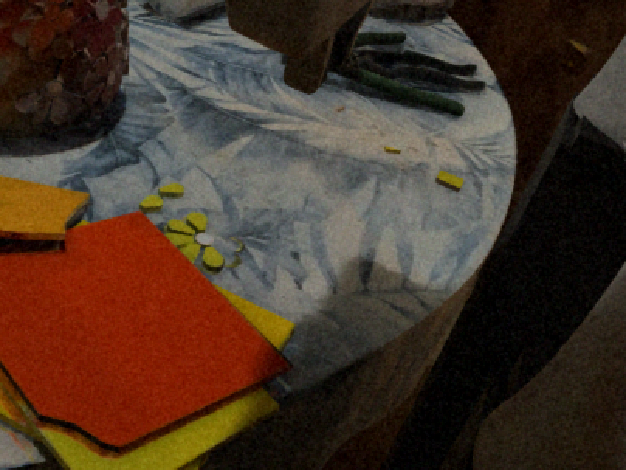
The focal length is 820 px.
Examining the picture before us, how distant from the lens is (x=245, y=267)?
1.691 feet

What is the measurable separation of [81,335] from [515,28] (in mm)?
1277

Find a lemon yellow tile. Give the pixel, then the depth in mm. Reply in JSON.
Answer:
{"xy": [98, 467], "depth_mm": 364}

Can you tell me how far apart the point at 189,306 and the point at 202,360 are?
0.040 meters

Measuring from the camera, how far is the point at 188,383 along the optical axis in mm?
410

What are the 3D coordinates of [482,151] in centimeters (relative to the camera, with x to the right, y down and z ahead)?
(14.8, -7.3, 72.8)

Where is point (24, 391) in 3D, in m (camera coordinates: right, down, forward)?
(-0.134, 0.073, 0.379)

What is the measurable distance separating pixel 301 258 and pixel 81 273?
0.149m

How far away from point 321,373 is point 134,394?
11.3 centimetres

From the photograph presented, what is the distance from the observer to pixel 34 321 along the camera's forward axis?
0.414m

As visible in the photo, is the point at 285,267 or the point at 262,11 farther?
the point at 285,267

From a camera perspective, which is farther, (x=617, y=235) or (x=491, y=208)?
(x=617, y=235)

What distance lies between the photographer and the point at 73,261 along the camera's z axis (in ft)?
1.496

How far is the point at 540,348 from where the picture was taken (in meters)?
0.911

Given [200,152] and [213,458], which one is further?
[200,152]

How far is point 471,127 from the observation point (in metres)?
0.759

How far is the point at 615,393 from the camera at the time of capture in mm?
345

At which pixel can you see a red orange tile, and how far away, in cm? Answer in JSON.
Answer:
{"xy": [65, 340], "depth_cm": 41.0}

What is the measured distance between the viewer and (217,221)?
54.5cm

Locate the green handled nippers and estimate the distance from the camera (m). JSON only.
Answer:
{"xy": [347, 72], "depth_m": 0.743}
